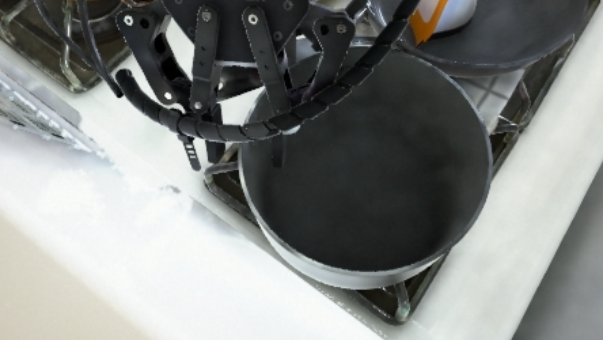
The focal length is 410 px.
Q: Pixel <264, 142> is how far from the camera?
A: approximately 32.9 cm
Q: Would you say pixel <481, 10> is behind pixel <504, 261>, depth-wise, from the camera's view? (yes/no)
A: yes
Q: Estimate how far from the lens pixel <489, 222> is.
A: approximately 36.8 cm
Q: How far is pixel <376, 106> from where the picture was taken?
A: approximately 36.1 cm
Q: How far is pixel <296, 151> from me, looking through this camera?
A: approximately 35.6 cm
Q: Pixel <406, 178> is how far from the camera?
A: approximately 34.0 cm
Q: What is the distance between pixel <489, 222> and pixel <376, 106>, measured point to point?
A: approximately 14.6 cm
